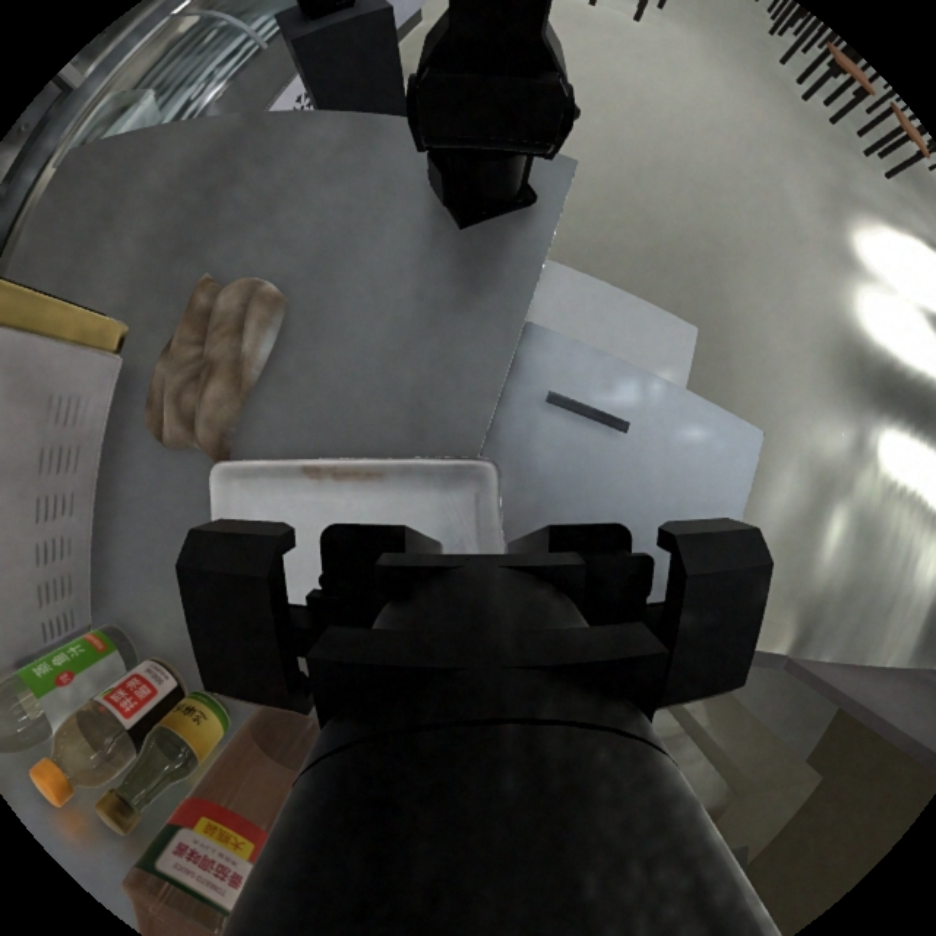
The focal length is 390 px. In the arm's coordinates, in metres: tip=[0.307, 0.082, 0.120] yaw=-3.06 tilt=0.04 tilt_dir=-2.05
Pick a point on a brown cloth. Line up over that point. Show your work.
Brown cloth: pixel (227, 341)
Spot straight below the gripper: (470, 529)
Gap right in the picture ~ -0.176 m
Gap up in the picture ~ 0.132 m
Picture right, in the arm's axes = (cos(yaw), sin(yaw)) = (cos(-3.06), sin(-3.06)) = (-0.997, -0.082)
Picture up, in the arm's axes = (-sin(yaw), cos(yaw)) = (0.082, -0.997)
Move = gap right * picture right + gap up * picture up = -0.176 * (-0.997, -0.082) + 0.132 * (0.082, -0.997) = (0.186, -0.117) m
Goal = tip + move = (0.307, 0.082) + (0.186, -0.117) = (0.493, -0.035) m
Distance to move = sqrt(0.186**2 + (-0.117)**2) = 0.220 m
Lined up before moving (within 0.02 m)? 0.220 >= 0.02, so no
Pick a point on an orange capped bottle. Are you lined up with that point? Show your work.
Orange capped bottle: pixel (146, 701)
Spot straight below the gripper: (470, 529)
Gap right in the picture ~ -0.271 m
Gap up in the picture ~ -0.152 m
Picture right, in the arm's axes = (cos(yaw), sin(yaw)) = (cos(-3.06), sin(-3.06)) = (-0.997, -0.082)
Picture up, in the arm's axes = (-sin(yaw), cos(yaw)) = (0.082, -0.997)
Move = gap right * picture right + gap up * picture up = -0.271 * (-0.997, -0.082) + (-0.152) * (0.082, -0.997) = (0.258, 0.174) m
Goal = tip + move = (0.307, 0.082) + (0.258, 0.174) = (0.565, 0.256) m
Distance to move = sqrt(0.258**2 + 0.174**2) = 0.311 m
Lined up (within 0.02 m)? 0.311 >= 0.02, so no
